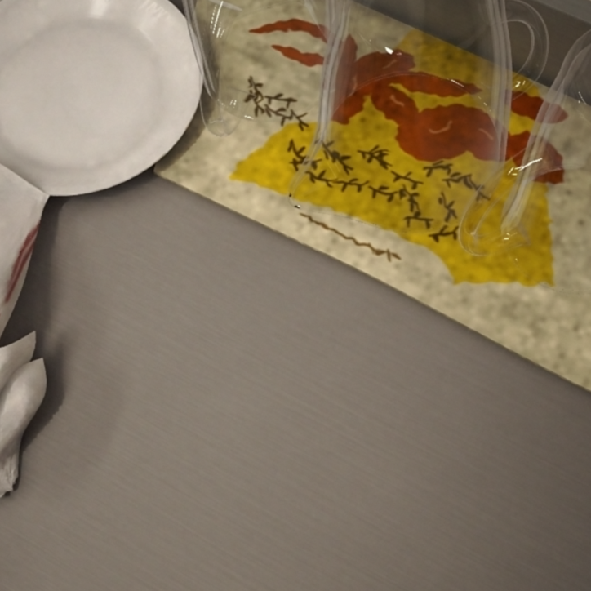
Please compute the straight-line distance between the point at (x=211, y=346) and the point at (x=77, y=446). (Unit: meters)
0.128
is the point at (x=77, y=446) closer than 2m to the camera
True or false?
True.
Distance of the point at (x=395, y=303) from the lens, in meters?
0.880
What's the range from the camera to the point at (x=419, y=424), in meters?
0.841
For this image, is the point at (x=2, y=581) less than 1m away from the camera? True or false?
True.
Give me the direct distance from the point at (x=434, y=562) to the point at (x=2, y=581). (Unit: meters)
0.313
